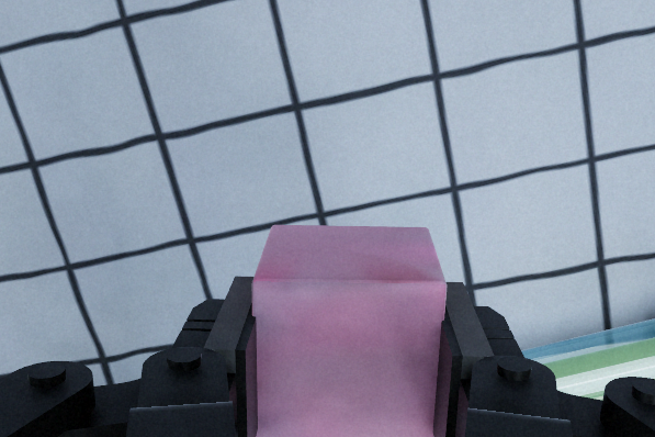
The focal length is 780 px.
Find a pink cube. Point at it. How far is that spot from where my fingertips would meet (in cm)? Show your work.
Where the fingertips would meet: at (347, 336), depth ~ 15.3 cm
Pink cube: at (353, 345), depth ~ 13.5 cm
Ahead = object depth - fingertip depth = 13.5 - 15.3 = -1.8 cm
Right of the fingertips ~ 0.1 cm
Down from the fingertips ~ 0.1 cm
Straight-line distance = sqrt(ahead**2 + right**2 + down**2) = sqrt((-1.8)**2 + 0.1**2 + 0.1**2) = 1.8 cm
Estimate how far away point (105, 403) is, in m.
0.112
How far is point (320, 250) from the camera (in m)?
0.146
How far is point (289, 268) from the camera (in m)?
0.136
